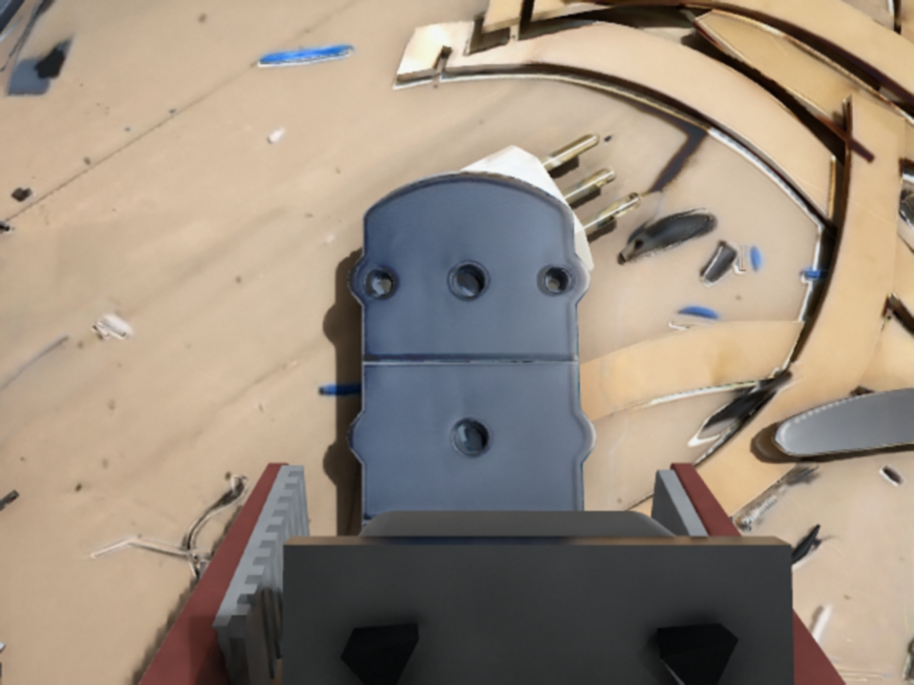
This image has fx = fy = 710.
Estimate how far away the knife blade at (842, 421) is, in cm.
17.4
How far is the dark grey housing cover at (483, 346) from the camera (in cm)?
15.2
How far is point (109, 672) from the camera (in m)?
0.160
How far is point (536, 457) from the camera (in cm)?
14.9
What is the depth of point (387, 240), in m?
0.155
